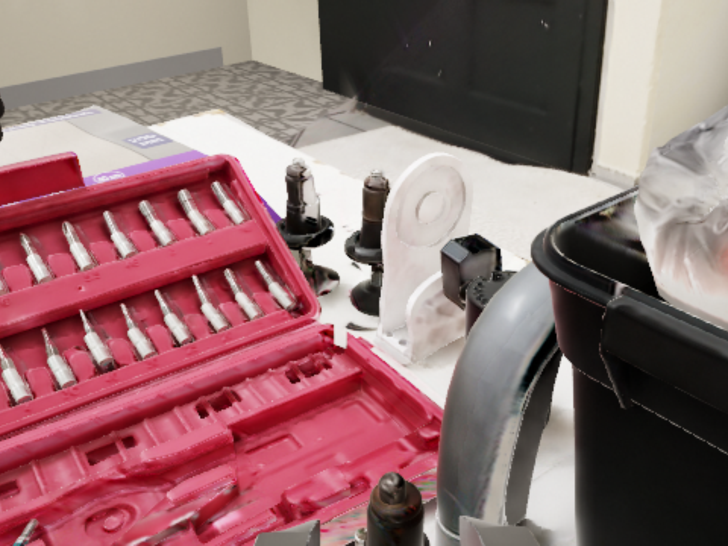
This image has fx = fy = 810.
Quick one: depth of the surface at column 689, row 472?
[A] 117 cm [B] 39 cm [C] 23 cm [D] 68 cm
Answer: [C]
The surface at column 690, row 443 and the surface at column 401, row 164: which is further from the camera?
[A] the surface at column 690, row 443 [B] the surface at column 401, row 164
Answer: [B]
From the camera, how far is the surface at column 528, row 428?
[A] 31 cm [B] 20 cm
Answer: [A]
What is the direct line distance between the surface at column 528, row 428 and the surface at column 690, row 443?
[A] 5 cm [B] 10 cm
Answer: [B]
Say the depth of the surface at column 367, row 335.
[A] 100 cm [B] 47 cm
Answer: [B]
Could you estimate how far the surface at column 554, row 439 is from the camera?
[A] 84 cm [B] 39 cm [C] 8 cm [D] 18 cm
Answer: [B]
